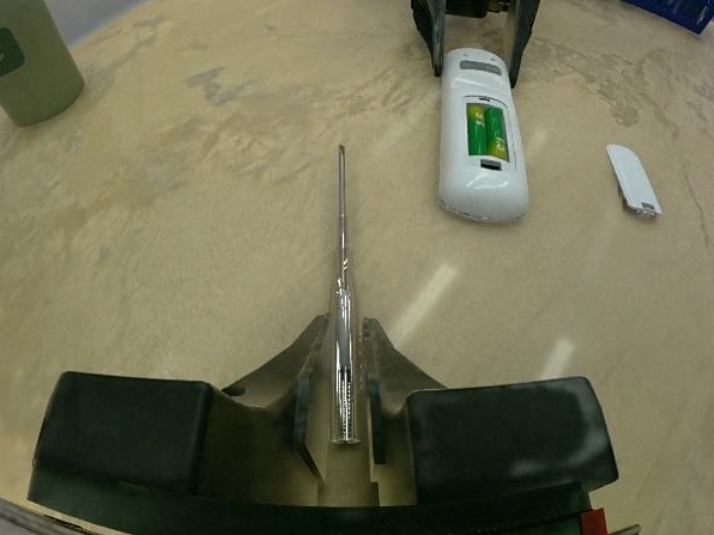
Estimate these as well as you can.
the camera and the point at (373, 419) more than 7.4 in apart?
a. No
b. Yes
a
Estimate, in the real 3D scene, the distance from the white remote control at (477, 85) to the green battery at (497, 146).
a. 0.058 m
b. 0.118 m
a
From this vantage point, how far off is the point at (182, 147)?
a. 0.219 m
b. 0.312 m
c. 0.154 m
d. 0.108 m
a
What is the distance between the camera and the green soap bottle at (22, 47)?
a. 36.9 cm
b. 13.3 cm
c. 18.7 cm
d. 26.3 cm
c
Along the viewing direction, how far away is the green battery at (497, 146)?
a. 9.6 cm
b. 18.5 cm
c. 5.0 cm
b
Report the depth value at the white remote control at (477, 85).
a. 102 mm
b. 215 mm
b
